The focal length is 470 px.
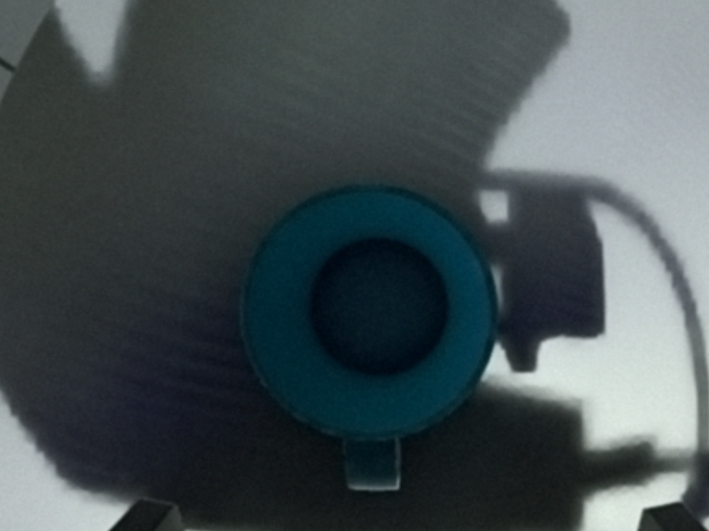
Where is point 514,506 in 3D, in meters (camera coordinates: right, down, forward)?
(0.050, 0.082, 0.138)

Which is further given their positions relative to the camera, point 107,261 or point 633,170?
point 107,261

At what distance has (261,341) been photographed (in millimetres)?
112

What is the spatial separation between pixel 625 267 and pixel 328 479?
0.393ft

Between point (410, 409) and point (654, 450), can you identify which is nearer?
point (410, 409)

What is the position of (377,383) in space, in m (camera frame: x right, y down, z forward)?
(0.006, 0.035, 0.135)

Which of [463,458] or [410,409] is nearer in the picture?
[410,409]

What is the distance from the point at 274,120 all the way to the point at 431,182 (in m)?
0.057

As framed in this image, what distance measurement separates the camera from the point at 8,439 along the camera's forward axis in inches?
6.37

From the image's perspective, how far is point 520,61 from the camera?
145 mm

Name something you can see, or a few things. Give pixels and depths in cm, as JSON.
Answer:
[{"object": "blue cup", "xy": [333, 331], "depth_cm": 14.5}]

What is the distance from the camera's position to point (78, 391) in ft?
0.518

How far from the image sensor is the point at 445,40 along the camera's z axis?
148 millimetres

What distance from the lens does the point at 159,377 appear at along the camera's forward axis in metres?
0.154

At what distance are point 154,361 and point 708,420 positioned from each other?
197 mm

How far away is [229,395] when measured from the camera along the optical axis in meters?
0.151

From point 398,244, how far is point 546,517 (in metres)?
0.106

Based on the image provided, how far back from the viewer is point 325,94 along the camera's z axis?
152 mm
